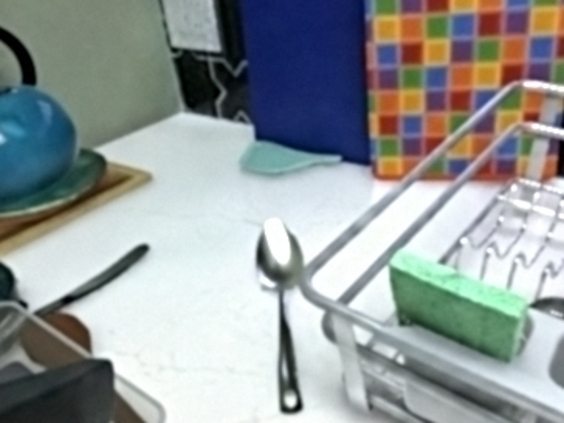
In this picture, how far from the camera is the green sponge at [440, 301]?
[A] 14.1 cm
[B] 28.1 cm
B

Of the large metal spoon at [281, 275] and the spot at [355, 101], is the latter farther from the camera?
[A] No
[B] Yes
B

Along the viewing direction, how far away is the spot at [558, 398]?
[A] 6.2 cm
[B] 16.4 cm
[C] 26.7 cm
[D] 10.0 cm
C

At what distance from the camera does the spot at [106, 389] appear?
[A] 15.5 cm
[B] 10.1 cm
B

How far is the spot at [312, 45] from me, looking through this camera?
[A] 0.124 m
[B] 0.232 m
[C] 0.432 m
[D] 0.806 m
D

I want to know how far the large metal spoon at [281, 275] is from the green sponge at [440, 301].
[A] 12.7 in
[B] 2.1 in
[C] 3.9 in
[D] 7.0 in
A

